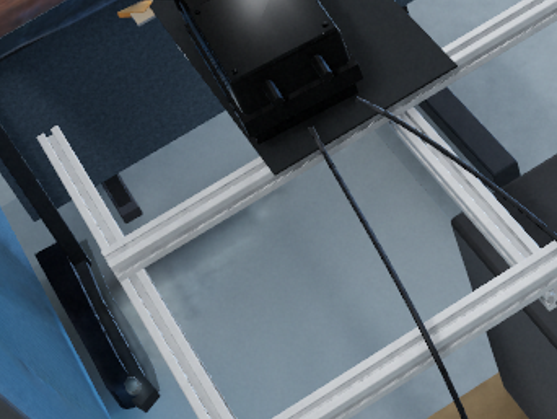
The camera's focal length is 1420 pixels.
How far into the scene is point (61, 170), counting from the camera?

about 1.16 m

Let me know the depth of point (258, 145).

about 1.08 m

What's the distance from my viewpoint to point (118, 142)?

about 1.98 m

